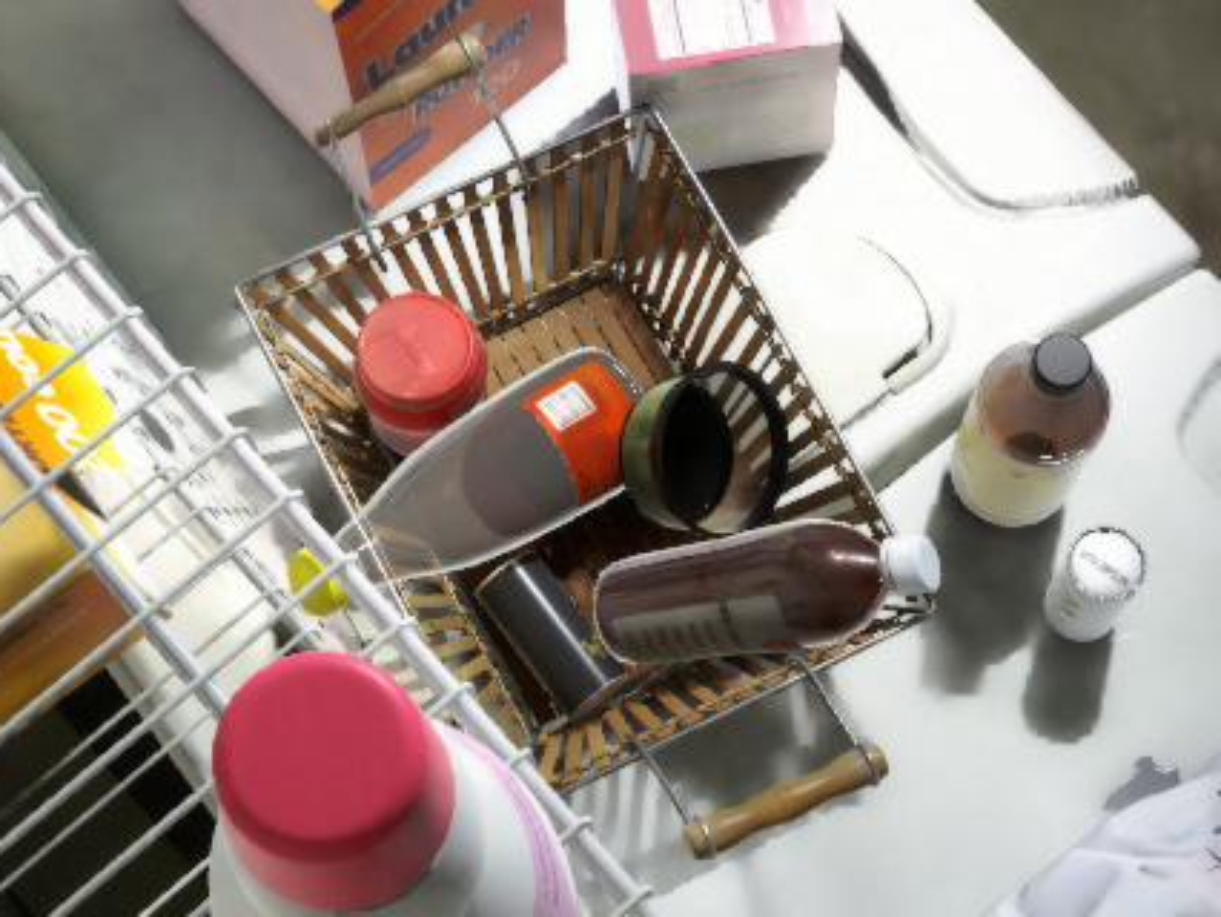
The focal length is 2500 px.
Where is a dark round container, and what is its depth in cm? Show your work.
Location: (663, 471)
Endpoints: (703, 364), (703, 535)
Size in pixels = 535 - 364 = 171 px
Actual size: about 9.1 cm
Distance = focal length * actual size / size in pixels = 2500 * 9.1 / 171 = 133.0 cm
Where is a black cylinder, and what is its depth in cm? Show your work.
Location: (580, 677)
Endpoints: (501, 567), (601, 700)
Size in pixels = sqrt((601 - 501)^2 + (700 - 567)^2) = 166 px
Actual size: about 9.0 cm
Distance = focal length * actual size / size in pixels = 2500 * 9.0 / 166 = 135.5 cm
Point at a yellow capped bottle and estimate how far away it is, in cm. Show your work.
Location: (525, 431)
Endpoints: (459, 418), (536, 541)
Size in pixels = sqrt((536 - 459)^2 + (541 - 418)^2) = 145 px
Actual size: about 7.7 cm
Distance = focal length * actual size / size in pixels = 2500 * 7.7 / 145 = 132.8 cm
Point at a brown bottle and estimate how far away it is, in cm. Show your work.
Location: (657, 606)
Endpoints: (596, 625), (887, 567)
Size in pixels = sqrt((887 - 596)^2 + (625 - 567)^2) = 297 px
Actual size: about 16.5 cm
Distance = focal length * actual size / size in pixels = 2500 * 16.5 / 297 = 138.9 cm
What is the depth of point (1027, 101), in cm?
156.7
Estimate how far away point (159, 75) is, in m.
1.53
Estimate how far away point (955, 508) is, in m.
1.42
